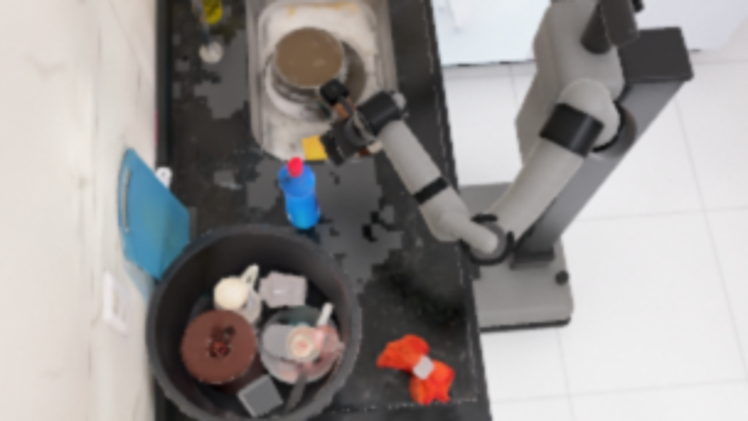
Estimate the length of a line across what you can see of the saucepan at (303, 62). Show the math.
Real size ≈ 17.2 cm
Opposite edges: (273, 62), (344, 62)
Size in the image = 344 − 273 = 71 px
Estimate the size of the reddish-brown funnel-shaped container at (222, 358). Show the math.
Real size ≈ 13.1 cm
Opposite edges: (189, 373), (253, 331)
Size in the image = √((253 − 189)² + (373 − 331)²) = 77 px
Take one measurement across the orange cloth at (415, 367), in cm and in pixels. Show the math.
Real size ≈ 15.8 cm
Opposite edges: (390, 342), (447, 399)
Size in the image = √((447 − 390)² + (399 − 342)²) = 81 px
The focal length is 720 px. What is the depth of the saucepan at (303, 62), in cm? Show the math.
Depth = focal length × real size / size in the image = 720 × 17.2 / 71 = 174.4 cm
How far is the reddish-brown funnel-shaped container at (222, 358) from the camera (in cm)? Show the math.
Depth = focal length × real size / size in the image = 720 × 13.1 / 77 = 122.5 cm
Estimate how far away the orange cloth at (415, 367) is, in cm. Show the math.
Depth = focal length × real size / size in the image = 720 × 15.8 / 81 = 140.4 cm
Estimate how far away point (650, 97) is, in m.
1.354
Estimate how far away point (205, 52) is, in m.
1.635
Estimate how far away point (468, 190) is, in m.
2.335
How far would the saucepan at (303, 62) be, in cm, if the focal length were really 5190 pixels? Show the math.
Depth = focal length × real size / size in the image = 5190 × 17.2 / 71 = 1257.3 cm
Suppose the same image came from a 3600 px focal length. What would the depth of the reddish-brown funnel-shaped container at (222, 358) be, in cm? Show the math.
Depth = focal length × real size / size in the image = 3600 × 13.1 / 77 = 612.5 cm
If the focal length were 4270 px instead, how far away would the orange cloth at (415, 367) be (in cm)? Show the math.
Depth = focal length × real size / size in the image = 4270 × 15.8 / 81 = 832.9 cm
